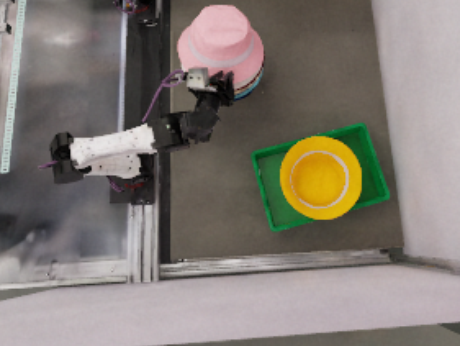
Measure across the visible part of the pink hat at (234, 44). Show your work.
True span ≈ 22.8 cm
Endpoints: (183, 32), (263, 52)
Apparent span = √((263 − 183)² + (52 − 32)²) = 82 px
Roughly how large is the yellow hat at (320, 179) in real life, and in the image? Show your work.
True span ≈ 24.4 cm
Endpoints: (320, 136), (320, 219)
Apparent span = 219 − 136 = 83 px
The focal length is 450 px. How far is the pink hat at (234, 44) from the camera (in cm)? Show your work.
Distance from the camera = focal length × true span ÷ apparent span = 450 × 22.8 ÷ 82 = 125.1 cm
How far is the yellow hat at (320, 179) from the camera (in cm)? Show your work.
Distance from the camera = focal length × true span ÷ apparent span = 450 × 24.4 ÷ 83 = 132.3 cm
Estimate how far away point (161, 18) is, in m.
1.58
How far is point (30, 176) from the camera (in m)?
1.41
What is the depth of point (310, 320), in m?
0.54
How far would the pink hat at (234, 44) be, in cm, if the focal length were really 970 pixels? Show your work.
Distance from the camera = focal length × true span ÷ apparent span = 970 × 22.8 ÷ 82 = 269.7 cm
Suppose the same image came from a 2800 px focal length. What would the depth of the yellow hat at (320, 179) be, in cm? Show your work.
Distance from the camera = focal length × true span ÷ apparent span = 2800 × 24.4 ÷ 83 = 823.1 cm
